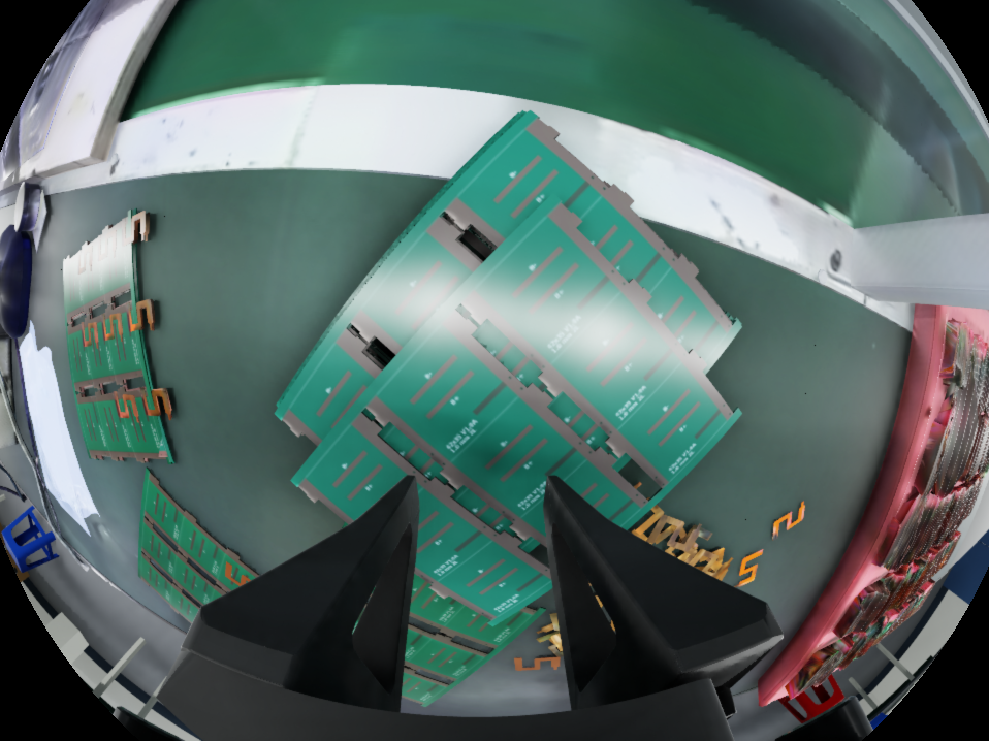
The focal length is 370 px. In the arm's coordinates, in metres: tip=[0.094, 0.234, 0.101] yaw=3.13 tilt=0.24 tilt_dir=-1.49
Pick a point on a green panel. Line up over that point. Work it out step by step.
Green panel: pixel (529, 289)
Going straight down, the gripper lands at: (482, 462)
Offset right in the image ≈ 0.015 m
Offset up in the image ≈ 0.061 m
Image right, in the arm's axes = (cos(yaw), sin(yaw)) = (cos(3.13), sin(3.13)) = (-1.000, 0.012)
Image up, in the arm's axes = (-sin(yaw), cos(yaw)) = (-0.012, -1.000)
Move = offset right * image right + offset up * image up = 0.015 * (-1.000, 0.012) + 0.061 * (-0.012, -1.000) = (-0.016, -0.061) m
Target = tip + move = (0.094, 0.234) + (-0.016, -0.061) = (0.078, 0.173) m
Distance to move = sqrt((-0.016)^2 + (-0.061)^2) = 0.063 m
Lined up before the move (within 0.02 m)? 0.063 >= 0.02, so no
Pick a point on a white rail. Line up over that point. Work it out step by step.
White rail: pixel (678, 173)
Going straight down, the gripper lands at: (482, 462)
Offset right in the image ≈ 0.084 m
Offset up in the image ≈ 0.117 m
Image right, in the arm's axes = (cos(yaw), sin(yaw)) = (cos(3.13), sin(3.13)) = (-1.000, 0.012)
Image up, in the arm's axes = (-sin(yaw), cos(yaw)) = (-0.012, -1.000)
Move = offset right * image right + offset up * image up = 0.084 * (-1.000, 0.012) + 0.117 * (-0.012, -1.000) = (-0.085, -0.116) m
Target = tip + move = (0.094, 0.234) + (-0.085, -0.116) = (0.009, 0.118) m
Distance to move = sqrt((-0.085)^2 + (-0.116)^2) = 0.144 m
Lined up before the move (within 0.02 m)? 0.144 >= 0.02, so no
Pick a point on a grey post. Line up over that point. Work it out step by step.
Grey post: pixel (878, 268)
Going straight down, the gripper lands at: (482, 462)
Offset right in the image ≈ 0.212 m
Offset up in the image ≈ 0.086 m
Image right, in the arm's axes = (cos(yaw), sin(yaw)) = (cos(3.13), sin(3.13)) = (-1.000, 0.012)
Image up, in the arm's axes = (-sin(yaw), cos(yaw)) = (-0.012, -1.000)
Move = offset right * image right + offset up * image up = 0.212 * (-1.000, 0.012) + 0.086 * (-0.012, -1.000) = (-0.213, -0.083) m
Target = tip + move = (0.094, 0.234) + (-0.213, -0.083) = (-0.119, 0.151) m
Distance to move = sqrt((-0.213)^2 + (-0.083)^2) = 0.229 m
Lined up before the move (within 0.02 m)? 0.229 >= 0.02, so no
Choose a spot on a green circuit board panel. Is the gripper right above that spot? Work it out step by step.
Green circuit board panel: pixel (109, 262)
Going straight down, the gripper lands at: (482, 462)
Offset right in the image ≈ -0.228 m
Offset up in the image ≈ 0.088 m
Image right, in the arm's axes = (cos(yaw), sin(yaw)) = (cos(3.13), sin(3.13)) = (-1.000, 0.012)
Image up, in the arm's axes = (-sin(yaw), cos(yaw)) = (-0.012, -1.000)
Move = offset right * image right + offset up * image up = -0.228 * (-1.000, 0.012) + 0.088 * (-0.012, -1.000) = (0.227, -0.091) m
Target = tip + move = (0.094, 0.234) + (0.227, -0.091) = (0.321, 0.143) m
Distance to move = sqrt(0.227^2 + (-0.091)^2) = 0.245 m
Lined up (within 0.02 m)? 0.245 >= 0.02, so no
